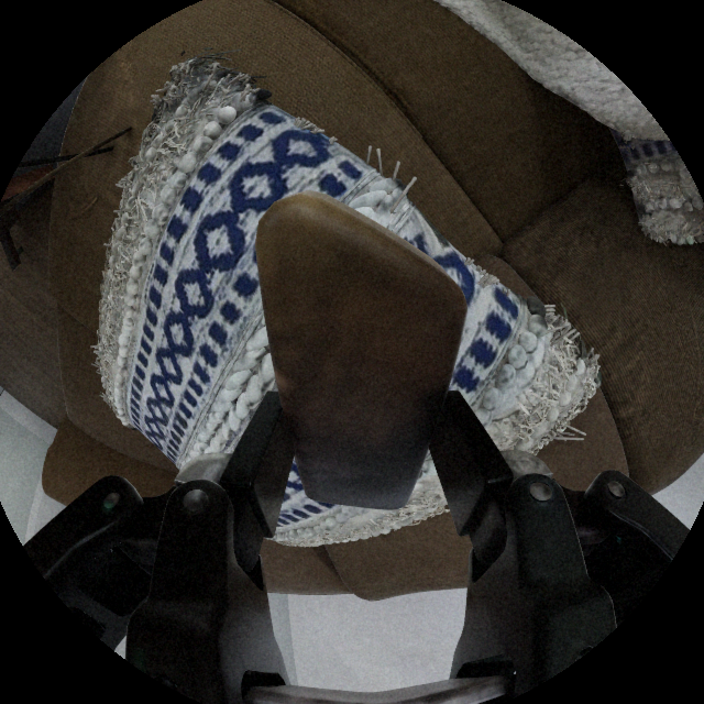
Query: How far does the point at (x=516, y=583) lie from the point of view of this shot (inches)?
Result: 0.8 inches
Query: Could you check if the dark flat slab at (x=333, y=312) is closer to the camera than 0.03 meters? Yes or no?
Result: no
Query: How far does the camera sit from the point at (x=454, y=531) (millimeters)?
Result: 260 millimeters
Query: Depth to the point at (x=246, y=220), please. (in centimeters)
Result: 13.6 centimeters
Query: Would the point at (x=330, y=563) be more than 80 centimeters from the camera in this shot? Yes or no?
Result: no
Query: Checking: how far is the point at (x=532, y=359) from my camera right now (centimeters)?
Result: 15.3 centimeters
